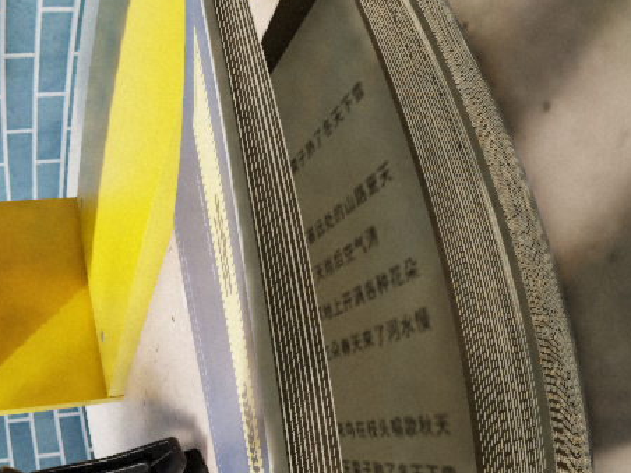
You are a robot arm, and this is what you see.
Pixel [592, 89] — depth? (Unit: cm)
That's 5.6 cm.
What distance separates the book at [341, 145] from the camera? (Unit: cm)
The depth is 8.9 cm.
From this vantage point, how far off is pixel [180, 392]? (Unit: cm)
Roughly 20.7 cm from the viewpoint.
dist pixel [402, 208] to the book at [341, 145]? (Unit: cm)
roughly 2.0 cm
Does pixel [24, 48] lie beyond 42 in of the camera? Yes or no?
no
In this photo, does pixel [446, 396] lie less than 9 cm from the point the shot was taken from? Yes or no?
yes
